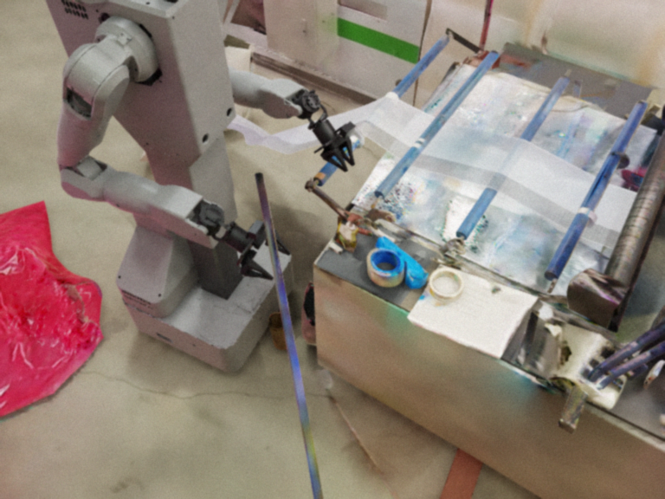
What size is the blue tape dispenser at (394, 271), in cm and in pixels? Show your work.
True size ~ 16.7 cm
Edges: (369, 251), (416, 288)
Size in the image = sqrt((416 - 369)**2 + (288 - 251)**2) = 60 px
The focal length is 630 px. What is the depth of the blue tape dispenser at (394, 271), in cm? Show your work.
Distance from the camera = focal length * true size / size in the image = 630 * 16.7 / 60 = 175.3 cm
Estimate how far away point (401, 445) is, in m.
2.280
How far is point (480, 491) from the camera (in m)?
2.177
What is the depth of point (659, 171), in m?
1.876
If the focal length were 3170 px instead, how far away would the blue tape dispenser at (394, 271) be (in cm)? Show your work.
Distance from the camera = focal length * true size / size in the image = 3170 * 16.7 / 60 = 882.3 cm
